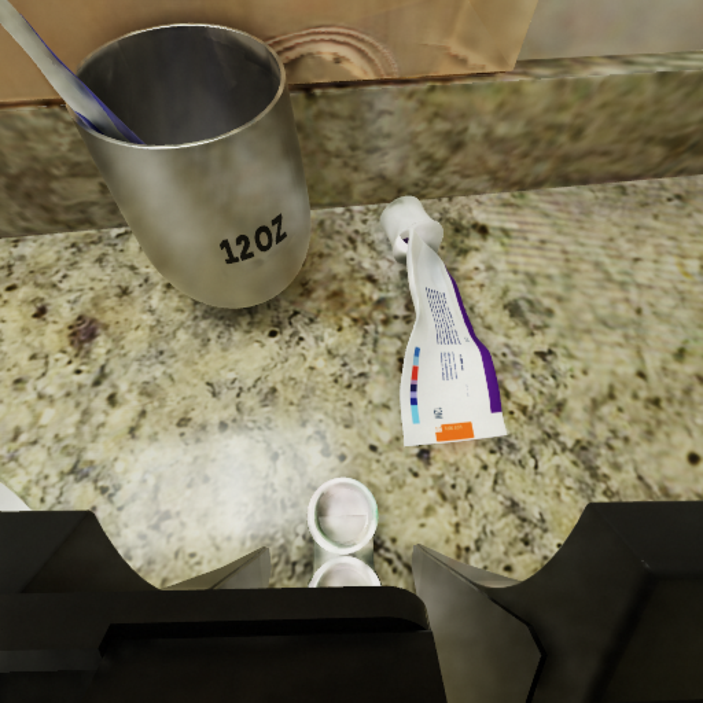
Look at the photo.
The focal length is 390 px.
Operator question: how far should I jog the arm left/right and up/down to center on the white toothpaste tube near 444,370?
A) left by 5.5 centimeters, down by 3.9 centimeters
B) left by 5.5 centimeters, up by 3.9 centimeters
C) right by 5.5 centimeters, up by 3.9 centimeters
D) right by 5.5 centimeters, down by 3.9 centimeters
C

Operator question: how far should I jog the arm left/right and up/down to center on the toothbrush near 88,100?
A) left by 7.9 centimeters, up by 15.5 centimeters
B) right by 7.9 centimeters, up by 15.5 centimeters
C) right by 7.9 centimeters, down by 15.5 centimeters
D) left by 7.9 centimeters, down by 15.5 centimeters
A

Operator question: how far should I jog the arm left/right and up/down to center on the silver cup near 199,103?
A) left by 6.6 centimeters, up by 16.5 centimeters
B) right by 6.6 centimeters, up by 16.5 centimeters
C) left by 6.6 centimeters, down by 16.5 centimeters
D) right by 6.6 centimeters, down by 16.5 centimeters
A

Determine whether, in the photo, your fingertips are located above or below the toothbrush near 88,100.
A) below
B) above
A

